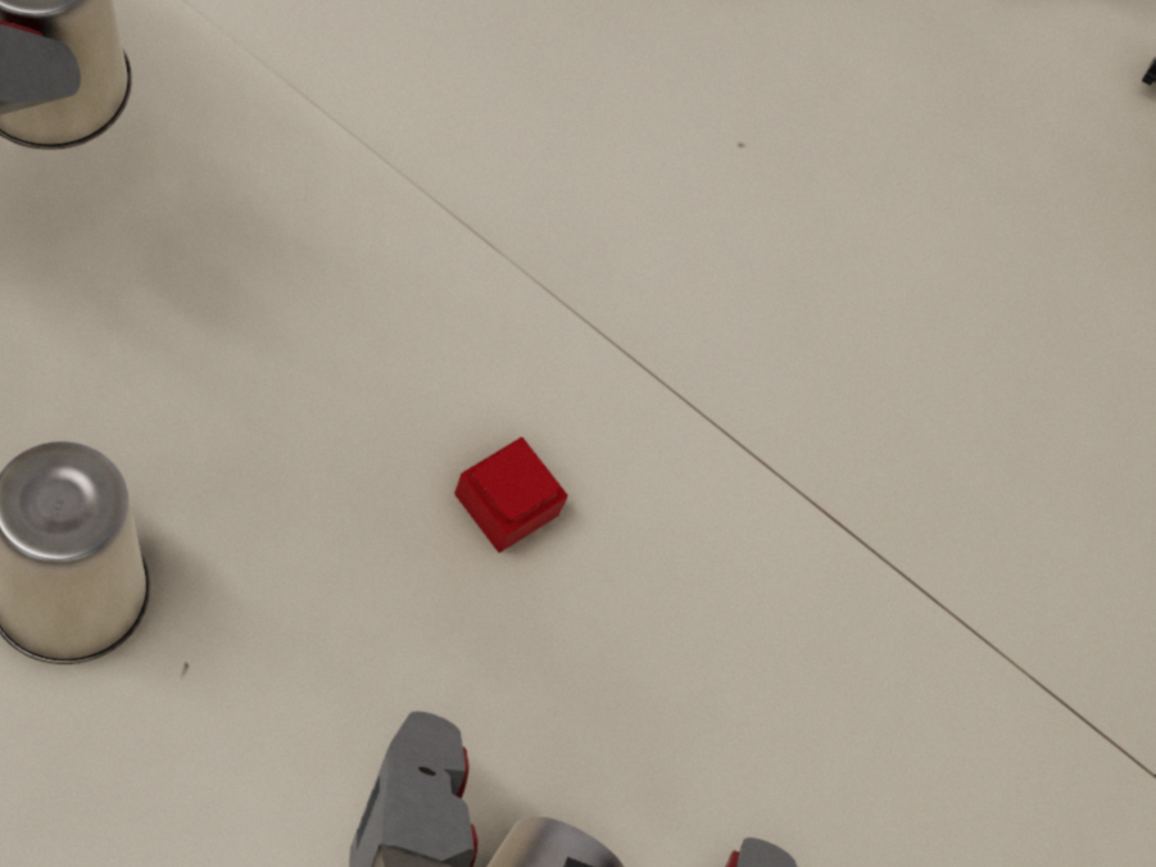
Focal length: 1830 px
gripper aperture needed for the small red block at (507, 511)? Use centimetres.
3.7 cm
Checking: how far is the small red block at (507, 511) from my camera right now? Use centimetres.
71.9 cm
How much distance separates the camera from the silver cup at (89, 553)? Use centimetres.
62.1 cm
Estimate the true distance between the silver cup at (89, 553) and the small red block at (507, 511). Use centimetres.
17.3 cm
